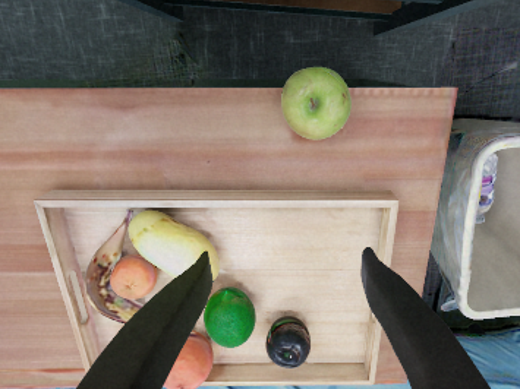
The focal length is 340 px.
Give an estimate of the distance between the green lime near [224, 307] and the black plum near [292, 338]. (Unit: centimetres) Format: JSON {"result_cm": 10}
How wide is the green apple, so I know how far to open the claw? (Unit: centimetres) Format: JSON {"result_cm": 7}
Checking: how far is the brown spotted banana near [112, 304] from the white trash bin near [491, 271]? (Unit: centimetres) Format: JSON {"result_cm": 69}
What's the depth to the green lime? (Unit: centimetres) Format: JSON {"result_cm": 42}
The black plum and the white trash bin: which one is nearer to the camera? Format: JSON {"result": "black plum"}
Let's figure out how wide the black plum is. (Unit: centimetres) Format: JSON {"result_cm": 6}
Compute the norm of the vector from the small orange tangerine near [128, 272] to the green apple near [328, 101]. (Unit: centimetres) Format: JSON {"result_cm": 31}
